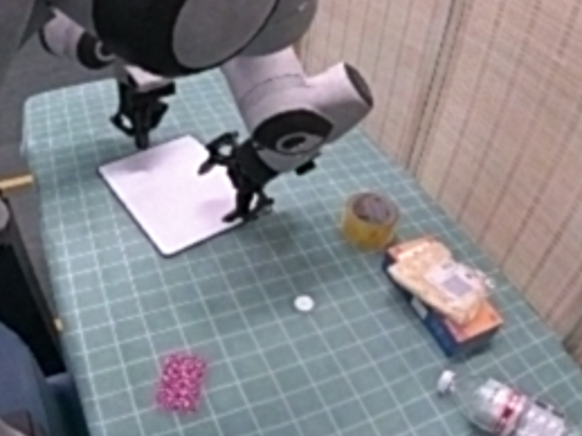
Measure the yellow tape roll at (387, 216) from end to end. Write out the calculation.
Actual size ≈ 9.2 cm
Opposite edges: (344, 212), (395, 229)
Size in the image = sqrt((395 - 344)^2 + (229 - 212)^2) = 54 px
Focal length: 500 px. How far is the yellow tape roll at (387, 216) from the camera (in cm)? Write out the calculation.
Distance = focal length * actual size / size in the image = 500 * 9.2 / 54 = 85.2 cm
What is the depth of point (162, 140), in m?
1.041
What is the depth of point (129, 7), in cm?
18.7
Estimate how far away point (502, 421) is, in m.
0.584
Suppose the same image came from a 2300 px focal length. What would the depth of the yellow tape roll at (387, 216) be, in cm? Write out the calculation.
Distance = focal length * actual size / size in the image = 2300 * 9.2 / 54 = 391.9 cm
